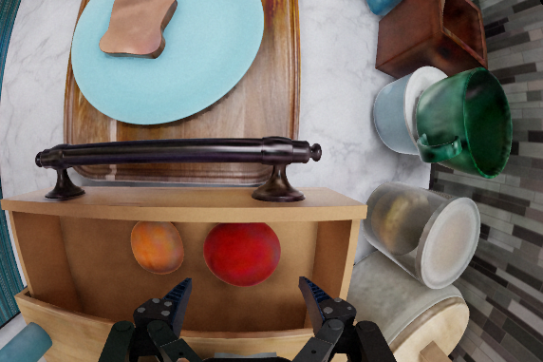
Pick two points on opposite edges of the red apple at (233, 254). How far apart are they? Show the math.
True size ~ 8.1 cm
Edge pixels: (203, 254), (280, 254)
Apparent size = 280 - 203 = 77 px
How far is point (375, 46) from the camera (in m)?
0.276
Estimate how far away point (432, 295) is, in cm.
18.8
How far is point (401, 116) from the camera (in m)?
0.223
